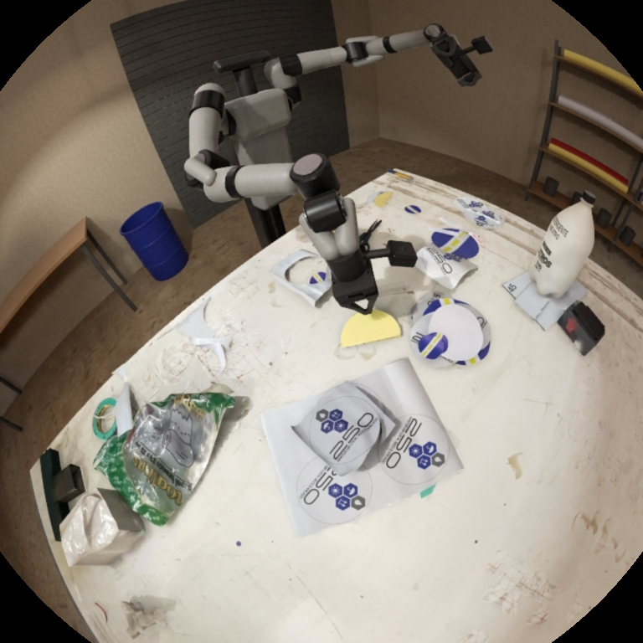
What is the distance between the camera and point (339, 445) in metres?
0.387

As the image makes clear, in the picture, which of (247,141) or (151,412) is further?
(247,141)

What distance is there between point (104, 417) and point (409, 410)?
672 millimetres

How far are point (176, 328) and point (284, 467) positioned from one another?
1.418ft

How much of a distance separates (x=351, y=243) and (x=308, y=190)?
100mm

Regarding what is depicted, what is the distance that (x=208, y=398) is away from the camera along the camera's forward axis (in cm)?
44.0

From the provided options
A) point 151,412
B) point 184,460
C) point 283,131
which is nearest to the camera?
point 184,460

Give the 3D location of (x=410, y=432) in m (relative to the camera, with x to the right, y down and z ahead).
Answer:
(0.149, 0.185, 0.412)

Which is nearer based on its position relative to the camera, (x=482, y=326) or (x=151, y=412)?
(x=151, y=412)

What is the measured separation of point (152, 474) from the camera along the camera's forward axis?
37.2cm

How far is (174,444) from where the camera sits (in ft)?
1.359

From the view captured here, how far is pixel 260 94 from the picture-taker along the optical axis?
58.7cm

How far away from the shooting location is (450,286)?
0.575m

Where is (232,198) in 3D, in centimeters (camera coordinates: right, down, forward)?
(-16.6, -23.0, 45.4)

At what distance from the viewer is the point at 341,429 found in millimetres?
403

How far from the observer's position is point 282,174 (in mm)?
372

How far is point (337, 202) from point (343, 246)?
0.064 m
